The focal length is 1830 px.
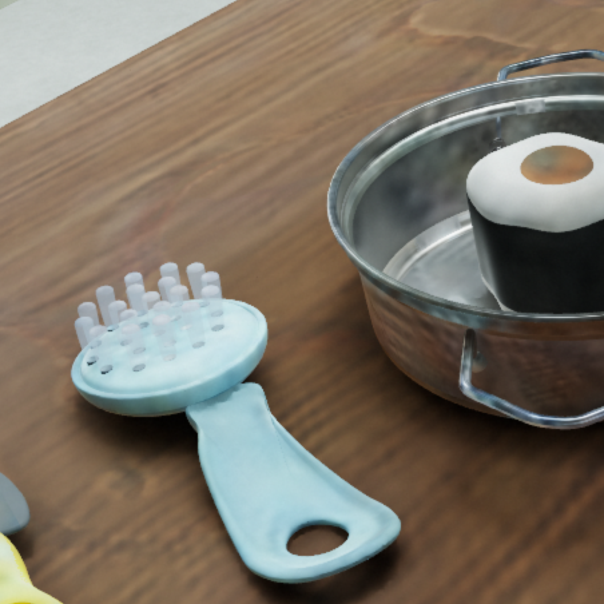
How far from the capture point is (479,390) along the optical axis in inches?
13.17

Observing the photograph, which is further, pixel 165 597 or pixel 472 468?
pixel 472 468

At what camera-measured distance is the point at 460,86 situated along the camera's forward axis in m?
0.495

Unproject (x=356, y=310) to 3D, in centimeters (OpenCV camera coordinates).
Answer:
(1.2, 0.2, 41.0)

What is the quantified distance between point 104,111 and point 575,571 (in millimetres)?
227

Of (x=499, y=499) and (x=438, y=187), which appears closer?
(x=499, y=499)

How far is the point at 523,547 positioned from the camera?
1.110 ft

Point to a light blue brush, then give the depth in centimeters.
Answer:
(275, 471), 35.7 centimeters

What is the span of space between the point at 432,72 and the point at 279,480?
18.2cm

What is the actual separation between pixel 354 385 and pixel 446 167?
0.065 metres

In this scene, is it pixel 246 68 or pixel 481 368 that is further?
pixel 246 68

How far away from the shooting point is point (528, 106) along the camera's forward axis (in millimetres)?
424

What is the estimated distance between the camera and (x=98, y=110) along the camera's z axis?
0.506 m

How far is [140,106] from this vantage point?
0.506m

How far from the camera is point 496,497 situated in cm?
35.1

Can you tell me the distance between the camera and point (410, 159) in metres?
0.416

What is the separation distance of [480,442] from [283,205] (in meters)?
0.109

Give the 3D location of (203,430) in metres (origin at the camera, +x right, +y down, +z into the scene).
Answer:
(-0.020, 0.026, 0.363)

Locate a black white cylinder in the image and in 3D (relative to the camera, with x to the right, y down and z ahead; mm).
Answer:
(564, 250), at (53, -10, 370)
